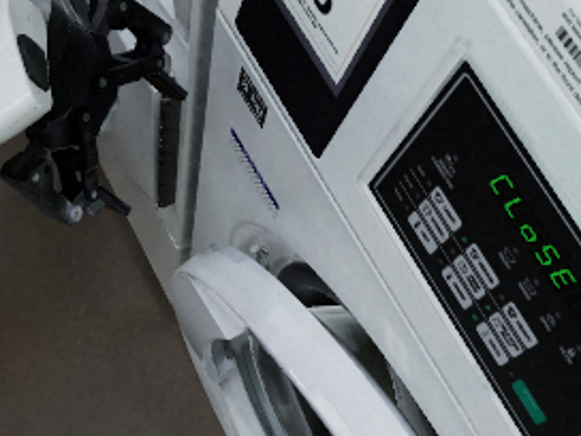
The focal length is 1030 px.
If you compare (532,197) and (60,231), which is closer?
(532,197)

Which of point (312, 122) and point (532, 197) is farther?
point (312, 122)

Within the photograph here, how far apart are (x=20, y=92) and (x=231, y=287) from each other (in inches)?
11.56

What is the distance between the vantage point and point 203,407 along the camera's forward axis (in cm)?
146.8

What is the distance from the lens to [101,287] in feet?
4.955

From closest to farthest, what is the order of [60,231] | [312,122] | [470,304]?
[470,304]
[312,122]
[60,231]

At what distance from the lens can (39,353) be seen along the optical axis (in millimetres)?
1465

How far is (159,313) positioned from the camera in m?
1.508

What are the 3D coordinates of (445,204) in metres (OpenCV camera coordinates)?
(0.081, -0.007, 0.544)

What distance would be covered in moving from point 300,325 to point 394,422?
0.319 ft

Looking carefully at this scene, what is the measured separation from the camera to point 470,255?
1.777 feet

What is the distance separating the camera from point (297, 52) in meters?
0.614

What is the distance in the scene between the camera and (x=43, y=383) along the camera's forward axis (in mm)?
1451

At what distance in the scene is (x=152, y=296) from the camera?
1515mm

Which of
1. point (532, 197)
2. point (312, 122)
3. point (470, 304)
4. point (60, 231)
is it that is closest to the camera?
point (532, 197)

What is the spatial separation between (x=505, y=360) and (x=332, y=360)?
0.183 m

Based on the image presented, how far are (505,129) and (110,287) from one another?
1102 millimetres

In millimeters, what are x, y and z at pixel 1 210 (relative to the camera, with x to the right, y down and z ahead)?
(-435, -11, 1532)

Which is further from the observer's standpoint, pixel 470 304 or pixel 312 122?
pixel 312 122

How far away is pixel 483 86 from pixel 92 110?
283 millimetres

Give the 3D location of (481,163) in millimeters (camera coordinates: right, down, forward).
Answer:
(92, -26, 506)

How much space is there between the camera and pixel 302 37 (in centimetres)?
60.3

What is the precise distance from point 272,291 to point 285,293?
0.011 meters
